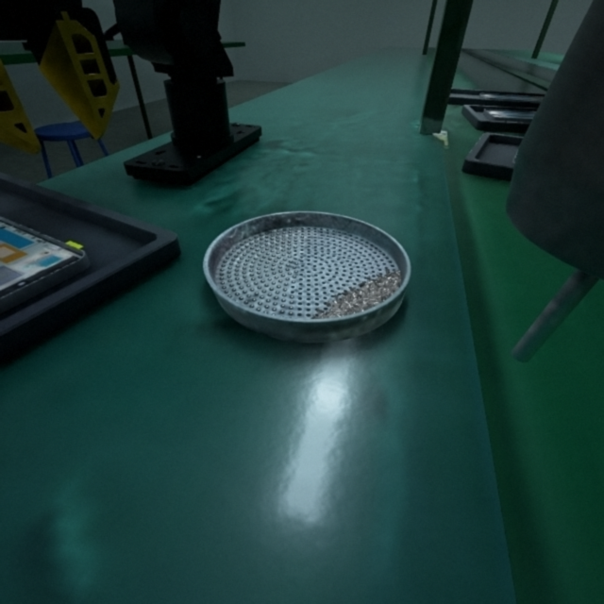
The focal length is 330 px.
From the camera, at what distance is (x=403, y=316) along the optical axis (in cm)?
17.7

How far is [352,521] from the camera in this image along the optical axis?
0.103 metres

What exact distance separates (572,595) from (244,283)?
169 millimetres

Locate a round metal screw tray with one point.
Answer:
(333, 256)

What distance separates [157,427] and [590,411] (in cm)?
17.1

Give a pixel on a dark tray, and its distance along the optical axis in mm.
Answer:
(124, 254), 212 mm

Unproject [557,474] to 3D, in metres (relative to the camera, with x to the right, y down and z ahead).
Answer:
(0.088, 0.059, 0.114)

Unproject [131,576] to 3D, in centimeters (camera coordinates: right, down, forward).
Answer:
(-4.7, 7.6, 9.2)

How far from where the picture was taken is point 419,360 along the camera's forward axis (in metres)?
0.154

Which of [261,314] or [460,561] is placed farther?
[261,314]

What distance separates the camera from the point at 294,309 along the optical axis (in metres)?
0.171

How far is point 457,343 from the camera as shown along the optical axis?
16.3 centimetres

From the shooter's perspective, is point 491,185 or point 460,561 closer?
point 460,561

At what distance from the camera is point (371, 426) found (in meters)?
0.128

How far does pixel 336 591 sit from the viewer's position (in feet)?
0.295

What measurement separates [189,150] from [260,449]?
1.091ft

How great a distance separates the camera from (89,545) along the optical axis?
9.7 cm

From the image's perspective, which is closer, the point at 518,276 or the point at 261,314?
the point at 261,314
